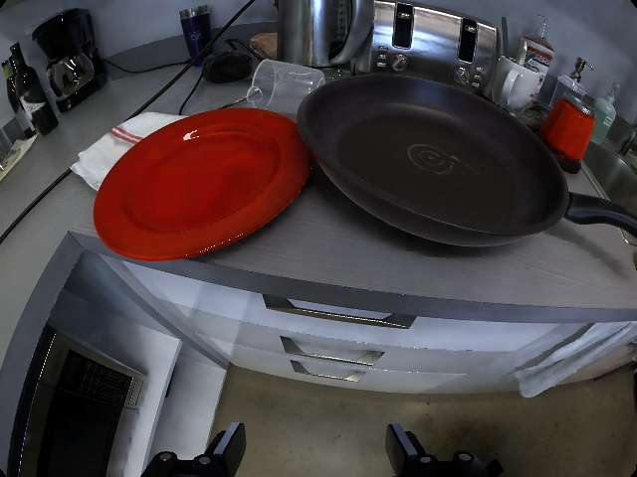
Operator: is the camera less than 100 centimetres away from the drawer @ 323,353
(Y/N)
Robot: Y
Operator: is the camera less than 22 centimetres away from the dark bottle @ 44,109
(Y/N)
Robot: N
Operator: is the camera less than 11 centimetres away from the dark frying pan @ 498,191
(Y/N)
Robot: N
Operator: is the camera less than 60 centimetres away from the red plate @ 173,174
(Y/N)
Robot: Y
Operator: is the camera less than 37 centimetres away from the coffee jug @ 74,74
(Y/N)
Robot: N
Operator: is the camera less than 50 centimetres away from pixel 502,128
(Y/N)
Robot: Y
